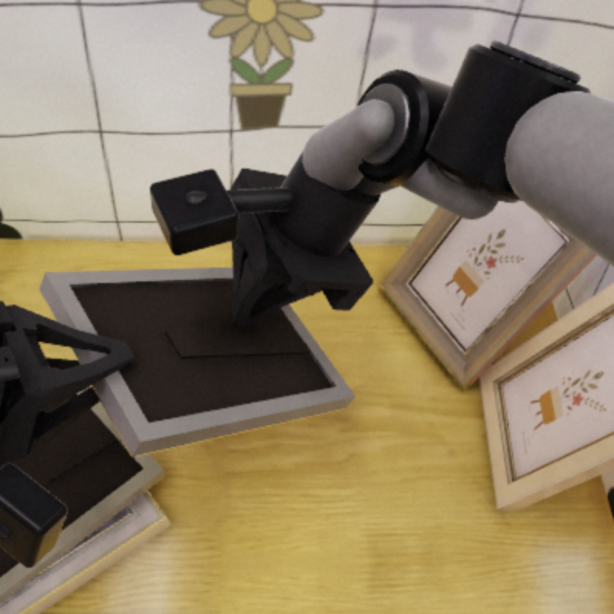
Distance from the surface at (532, 405) to the surface at (347, 580)?
Answer: Roughly 23.2 centimeters.
What is the depth value of the surface at (317, 373)?
Answer: Depth: 57.2 centimeters.
Depth estimate for the surface at (54, 508), please.
Answer: About 36.8 centimeters.
